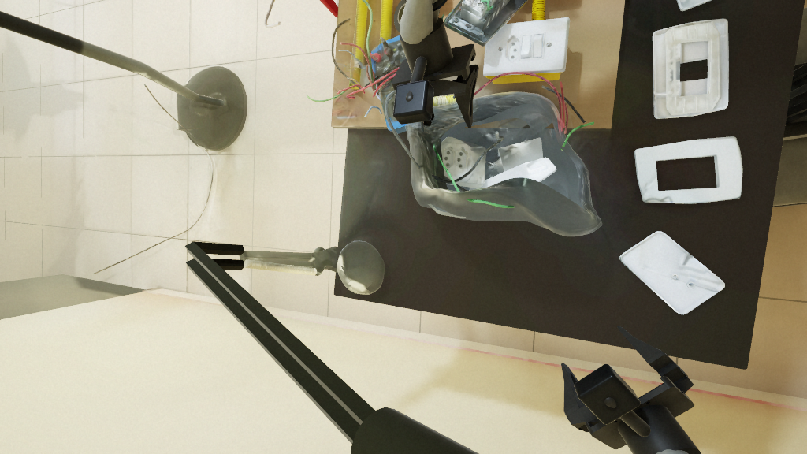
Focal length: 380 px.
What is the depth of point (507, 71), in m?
0.54
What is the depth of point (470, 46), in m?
0.49
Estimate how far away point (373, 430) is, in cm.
24.7
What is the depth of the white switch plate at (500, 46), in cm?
50.2
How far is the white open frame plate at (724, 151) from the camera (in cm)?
51.9
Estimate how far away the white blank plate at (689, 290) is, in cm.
50.4
